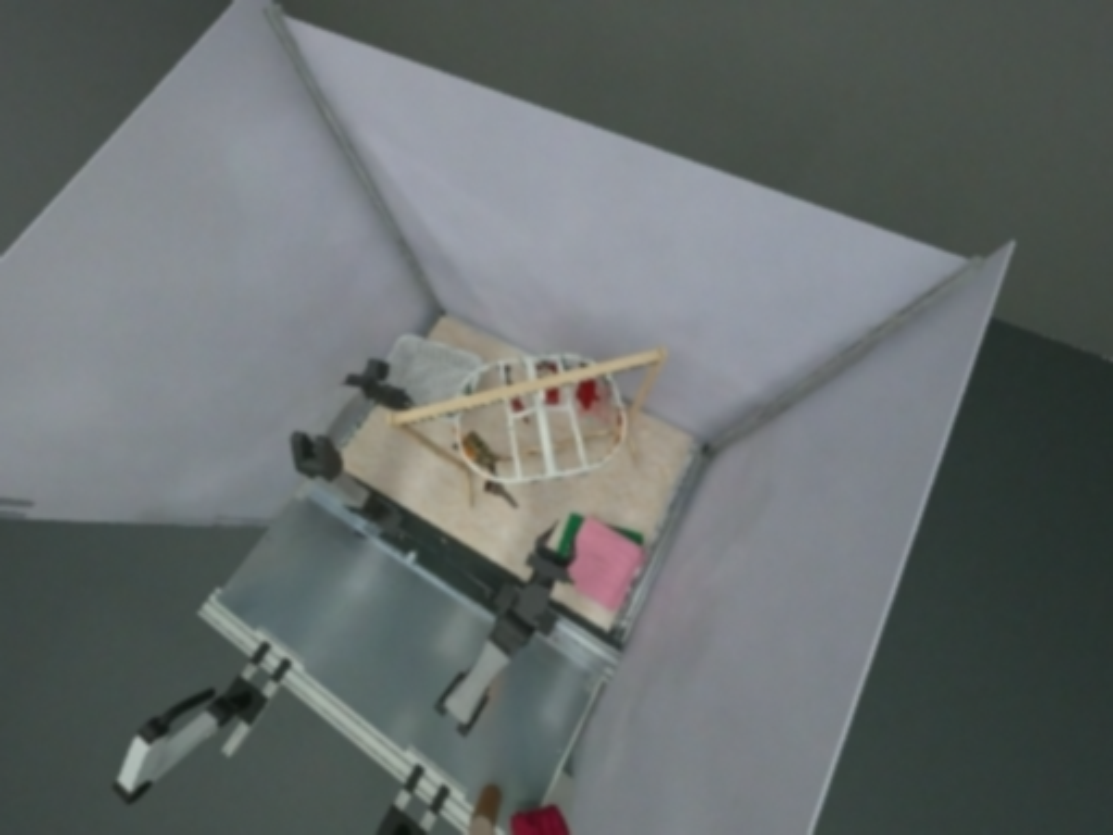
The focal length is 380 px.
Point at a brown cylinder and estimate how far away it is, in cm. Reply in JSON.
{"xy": [490, 792], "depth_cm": 102.2}
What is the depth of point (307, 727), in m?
1.765
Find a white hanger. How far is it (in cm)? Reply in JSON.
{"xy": [468, 459], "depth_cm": 85.3}
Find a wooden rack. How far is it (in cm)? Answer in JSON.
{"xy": [594, 372], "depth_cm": 79.7}
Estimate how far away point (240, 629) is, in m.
1.215
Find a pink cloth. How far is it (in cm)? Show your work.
Pixel: (598, 559)
Edges: (584, 595), (619, 533)
Apparent size = sqrt((619 - 584)^2 + (595 - 533)^2) = 71 px
Actual size: about 21.9 cm
Distance = focal length * actual size / apparent size = 380 * 21.9 / 71 = 117.2 cm
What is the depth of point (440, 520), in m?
1.299
